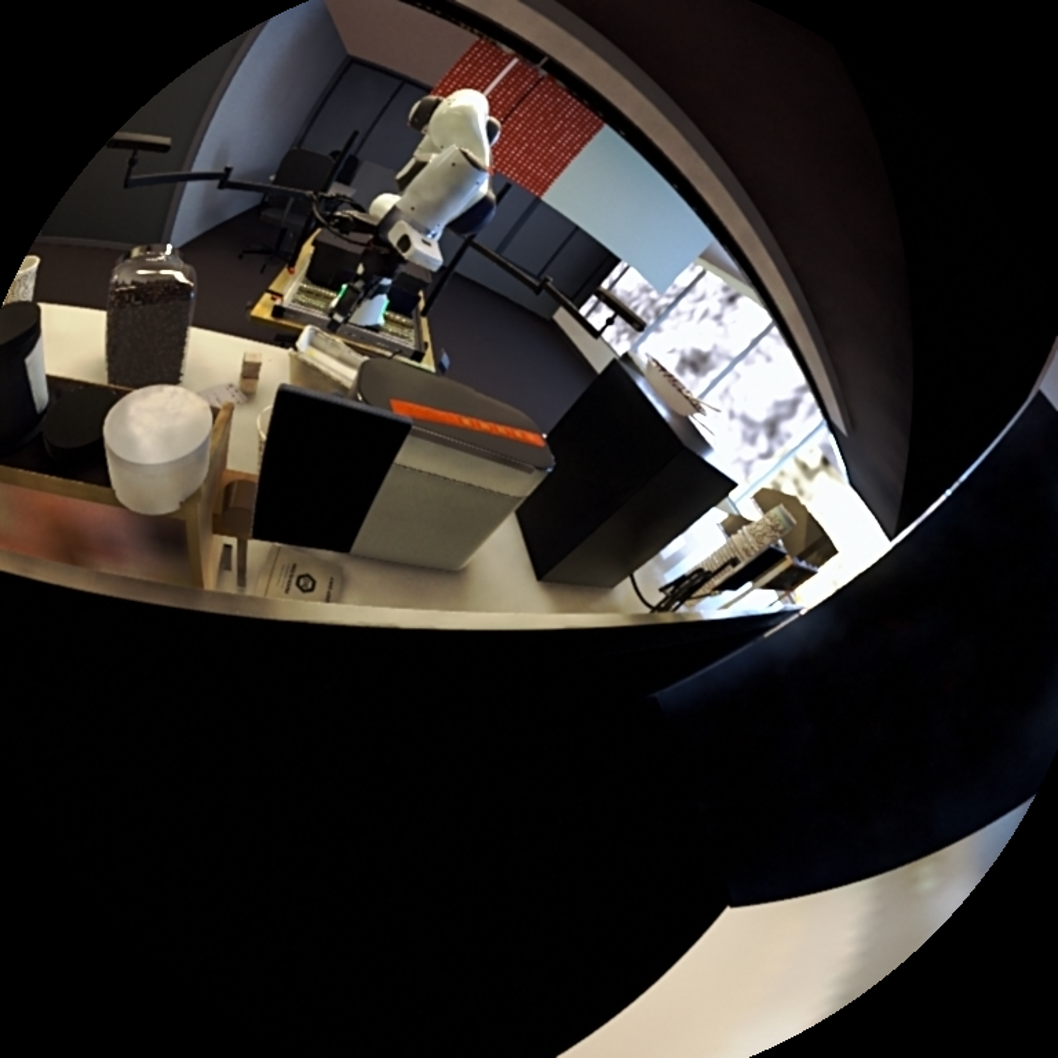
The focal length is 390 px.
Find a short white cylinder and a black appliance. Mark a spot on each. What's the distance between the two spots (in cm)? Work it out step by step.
Short white cylinder: at (157, 434), depth ≈ 15.4 cm
Black appliance: at (608, 491), depth ≈ 56.6 cm
Gap across the image ≈ 33.4 cm
Depth gap = 56.6 - 15.4 = 41.2 cm
Total distance = √(gap across the image² + depth gap²) = √(33.4² + 41.2²) = 53.0 cm
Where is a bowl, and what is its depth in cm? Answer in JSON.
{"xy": [664, 382], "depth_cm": 57.0}
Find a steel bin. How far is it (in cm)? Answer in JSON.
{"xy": [485, 477], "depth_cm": 42.5}
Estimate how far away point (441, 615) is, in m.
0.378
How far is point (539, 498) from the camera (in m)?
0.690
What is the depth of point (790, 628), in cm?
150.4
